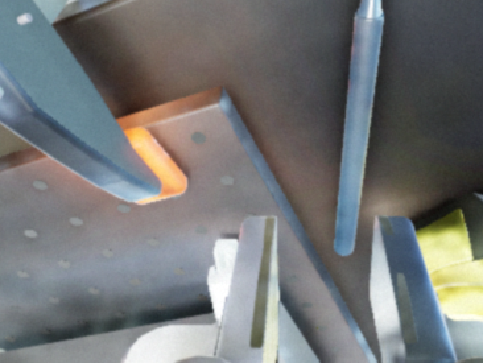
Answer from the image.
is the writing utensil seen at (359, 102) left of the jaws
No
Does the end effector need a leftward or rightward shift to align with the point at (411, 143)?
right
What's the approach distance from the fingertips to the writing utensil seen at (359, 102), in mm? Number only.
107
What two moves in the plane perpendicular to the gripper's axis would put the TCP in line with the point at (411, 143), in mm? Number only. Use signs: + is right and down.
[43, 31]
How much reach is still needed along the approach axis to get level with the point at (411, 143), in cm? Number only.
12.5
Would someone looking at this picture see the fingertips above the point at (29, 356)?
Yes
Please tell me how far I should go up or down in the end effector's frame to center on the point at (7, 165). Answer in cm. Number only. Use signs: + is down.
3.9
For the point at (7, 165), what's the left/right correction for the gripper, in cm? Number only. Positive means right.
-13.0
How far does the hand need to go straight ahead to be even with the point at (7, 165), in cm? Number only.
11.9
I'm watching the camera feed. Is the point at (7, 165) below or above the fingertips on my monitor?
Above
